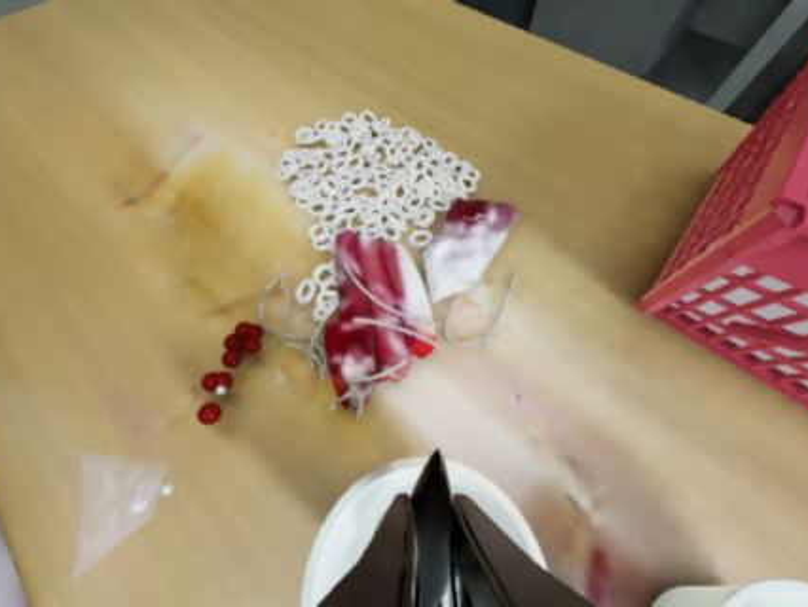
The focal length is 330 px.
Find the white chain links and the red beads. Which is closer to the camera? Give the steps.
White chain links: at (442, 179), depth ≈ 26.9 cm
Red beads: at (234, 346), depth ≈ 18.6 cm
Depths: 18.6 < 26.9
Closer to the camera: red beads
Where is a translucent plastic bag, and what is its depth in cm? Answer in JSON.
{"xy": [101, 509], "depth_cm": 16.0}
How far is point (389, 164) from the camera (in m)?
0.283
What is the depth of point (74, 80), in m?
0.336
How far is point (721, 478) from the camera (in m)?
0.175
